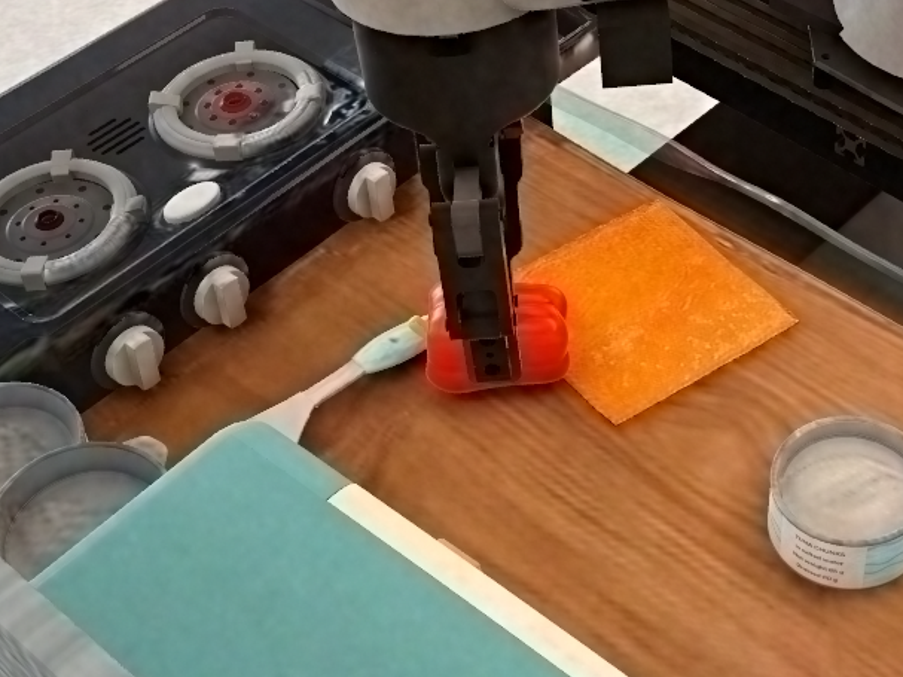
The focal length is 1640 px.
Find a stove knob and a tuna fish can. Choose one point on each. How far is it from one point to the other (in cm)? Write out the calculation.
Stove knob: pixel (226, 299), depth: about 74.9 cm
Tuna fish can: pixel (847, 482), depth: about 66.1 cm
Offset across the image: about 28.1 cm
Depth offset = 74.9 - 66.1 = 8.8 cm
Total distance = sqrt(offset across the image^2 + depth offset^2) = sqrt(28.1^2 + 8.8^2) = 29.4 cm
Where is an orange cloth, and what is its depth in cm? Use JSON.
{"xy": [665, 286], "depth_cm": 77.4}
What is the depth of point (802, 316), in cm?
76.1
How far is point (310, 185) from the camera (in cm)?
78.1
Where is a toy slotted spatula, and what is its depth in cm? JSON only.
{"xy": [292, 424], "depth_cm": 70.9}
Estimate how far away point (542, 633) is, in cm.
46.6
